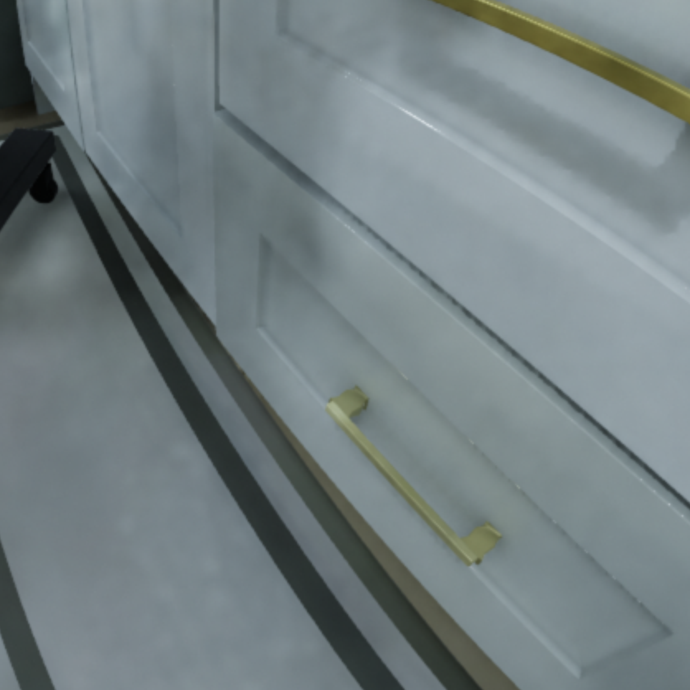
How far away from the viewer does the surface at 636,631 sit?
(A) 0.852 m
(B) 0.297 m
(C) 0.175 m
(D) 0.503 m
-> B
How far away from the viewer does the surface at 20,68 sit?
(A) 2.083 m
(B) 1.034 m
-> B
How far away from the viewer does the surface at 304,99 sit?
(A) 2.960 m
(B) 1.424 m
(C) 0.685 m
(D) 0.329 m
-> D
